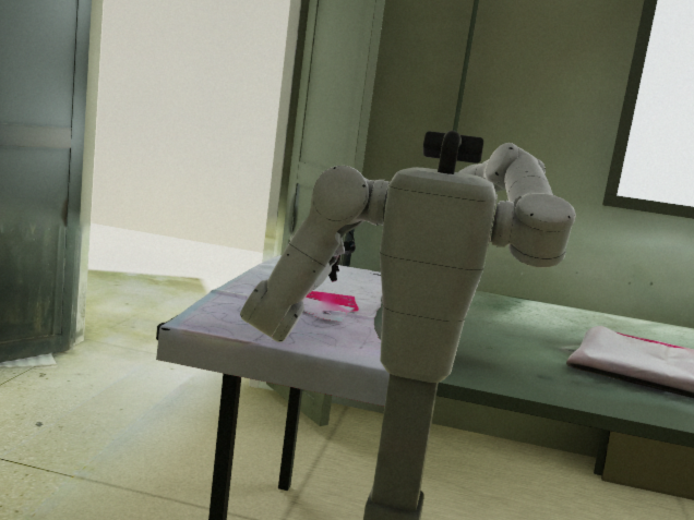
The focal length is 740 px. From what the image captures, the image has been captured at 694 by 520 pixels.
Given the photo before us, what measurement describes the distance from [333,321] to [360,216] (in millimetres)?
582

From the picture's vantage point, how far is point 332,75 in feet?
10.398

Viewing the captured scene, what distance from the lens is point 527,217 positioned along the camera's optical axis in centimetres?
144.0

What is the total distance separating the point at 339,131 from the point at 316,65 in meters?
0.354

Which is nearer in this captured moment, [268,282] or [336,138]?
[268,282]

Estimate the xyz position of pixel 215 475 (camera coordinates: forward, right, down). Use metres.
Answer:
(2.005, -0.355, 0.583)

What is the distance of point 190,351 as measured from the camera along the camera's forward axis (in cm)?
181.8

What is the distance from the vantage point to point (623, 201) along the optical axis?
320.2cm

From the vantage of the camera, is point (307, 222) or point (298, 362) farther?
point (298, 362)

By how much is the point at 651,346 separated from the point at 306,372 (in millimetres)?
985

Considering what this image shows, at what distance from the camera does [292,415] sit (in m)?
2.743

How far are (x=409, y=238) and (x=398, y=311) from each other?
153 mm

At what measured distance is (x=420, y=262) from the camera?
1.454 m

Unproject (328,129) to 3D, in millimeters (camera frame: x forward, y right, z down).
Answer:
(3197, -77, -563)

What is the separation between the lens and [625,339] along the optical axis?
2090mm

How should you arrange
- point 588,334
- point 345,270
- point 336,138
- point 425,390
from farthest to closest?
point 336,138, point 345,270, point 588,334, point 425,390

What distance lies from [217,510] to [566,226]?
122.8cm

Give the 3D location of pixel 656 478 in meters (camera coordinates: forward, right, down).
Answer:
(3.188, 1.326, 0.935)

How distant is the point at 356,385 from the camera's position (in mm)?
1742

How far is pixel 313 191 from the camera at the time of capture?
152.8 centimetres

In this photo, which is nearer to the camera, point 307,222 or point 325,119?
point 307,222

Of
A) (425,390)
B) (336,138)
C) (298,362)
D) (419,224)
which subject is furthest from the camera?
(336,138)

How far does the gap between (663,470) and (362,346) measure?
6.471ft
